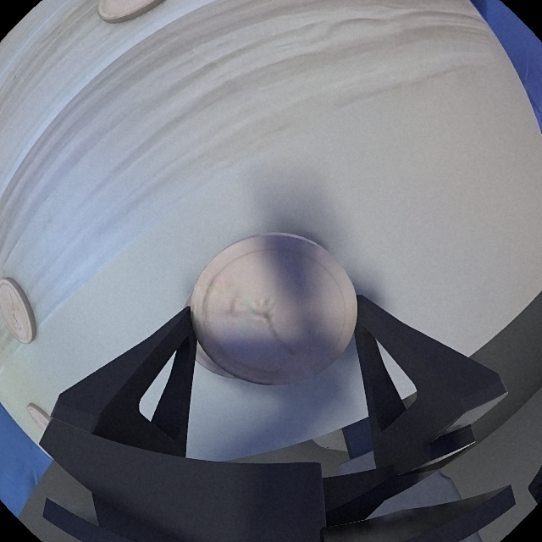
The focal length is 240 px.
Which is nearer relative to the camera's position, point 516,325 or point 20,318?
point 20,318

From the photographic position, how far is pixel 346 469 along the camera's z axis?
327 mm

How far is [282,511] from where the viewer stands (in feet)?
0.092

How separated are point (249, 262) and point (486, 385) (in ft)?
0.312

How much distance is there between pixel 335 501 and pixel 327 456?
1.721m

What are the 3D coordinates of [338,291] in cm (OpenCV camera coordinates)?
(3.0, 0.9, 10.6)

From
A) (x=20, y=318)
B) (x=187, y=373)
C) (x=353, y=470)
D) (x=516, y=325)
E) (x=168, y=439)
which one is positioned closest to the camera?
(x=168, y=439)

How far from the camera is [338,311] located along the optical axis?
0.109 metres

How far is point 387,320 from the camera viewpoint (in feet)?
0.266

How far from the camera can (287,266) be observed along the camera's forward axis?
103 mm

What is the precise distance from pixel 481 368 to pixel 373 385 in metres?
0.051

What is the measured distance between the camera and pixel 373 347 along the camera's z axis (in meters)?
0.098

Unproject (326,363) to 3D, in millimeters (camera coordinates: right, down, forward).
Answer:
(28, 47, 116)

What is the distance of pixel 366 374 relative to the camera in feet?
0.313

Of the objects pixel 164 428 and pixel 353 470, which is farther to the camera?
pixel 353 470

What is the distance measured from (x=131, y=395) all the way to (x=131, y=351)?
0.018 m

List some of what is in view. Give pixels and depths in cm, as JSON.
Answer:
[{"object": "round coaster", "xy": [239, 296], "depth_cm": 10.7}]

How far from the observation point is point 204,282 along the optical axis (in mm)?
105
